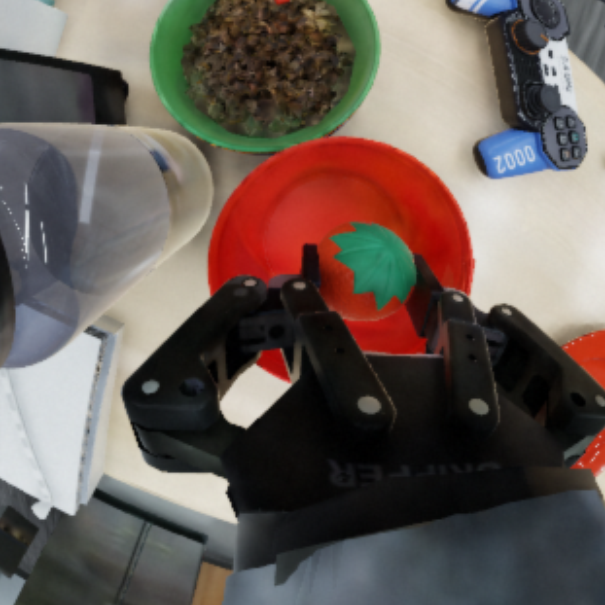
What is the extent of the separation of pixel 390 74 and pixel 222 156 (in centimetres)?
12.8

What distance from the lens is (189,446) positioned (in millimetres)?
73

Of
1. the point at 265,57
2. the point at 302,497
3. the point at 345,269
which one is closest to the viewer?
the point at 302,497

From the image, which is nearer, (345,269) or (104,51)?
(345,269)

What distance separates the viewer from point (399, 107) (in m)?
0.219

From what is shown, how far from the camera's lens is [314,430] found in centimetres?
7.3

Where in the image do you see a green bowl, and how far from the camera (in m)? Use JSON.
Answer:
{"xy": [185, 6], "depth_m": 0.151}

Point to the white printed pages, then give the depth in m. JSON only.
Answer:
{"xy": [61, 386], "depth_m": 0.255}

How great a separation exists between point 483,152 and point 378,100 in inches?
3.05

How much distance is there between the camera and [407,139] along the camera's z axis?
22.7cm

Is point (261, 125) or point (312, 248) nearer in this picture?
point (312, 248)

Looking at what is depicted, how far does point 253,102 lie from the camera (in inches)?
7.07

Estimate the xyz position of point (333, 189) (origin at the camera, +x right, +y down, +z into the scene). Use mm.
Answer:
(21, -77, 241)

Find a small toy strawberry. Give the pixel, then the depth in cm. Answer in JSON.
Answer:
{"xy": [366, 277], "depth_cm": 13.4}

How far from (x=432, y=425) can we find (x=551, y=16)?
0.875 ft

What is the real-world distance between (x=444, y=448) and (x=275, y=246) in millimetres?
206

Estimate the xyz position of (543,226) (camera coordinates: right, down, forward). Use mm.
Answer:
(192, -63, 245)

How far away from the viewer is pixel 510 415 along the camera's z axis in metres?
0.078

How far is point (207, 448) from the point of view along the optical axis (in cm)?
7.3

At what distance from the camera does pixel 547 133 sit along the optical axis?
0.594ft
